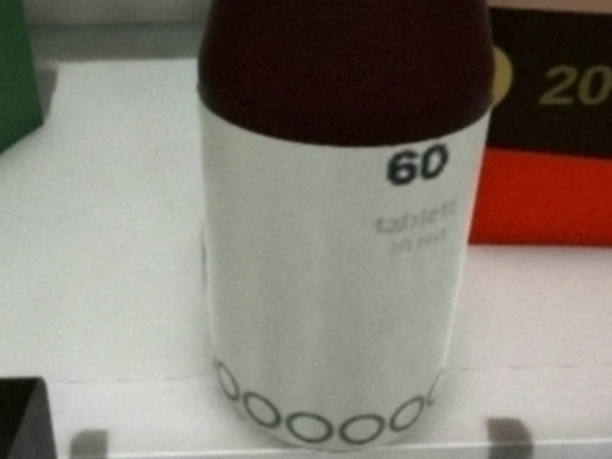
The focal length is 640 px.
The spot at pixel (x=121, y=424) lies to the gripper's left.
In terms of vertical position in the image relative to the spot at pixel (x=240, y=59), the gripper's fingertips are further down.
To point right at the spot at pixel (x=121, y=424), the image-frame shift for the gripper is down.
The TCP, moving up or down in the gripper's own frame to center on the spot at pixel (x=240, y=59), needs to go 37 millimetres up.
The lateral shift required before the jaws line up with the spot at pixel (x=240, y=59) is 12 millimetres to the left.
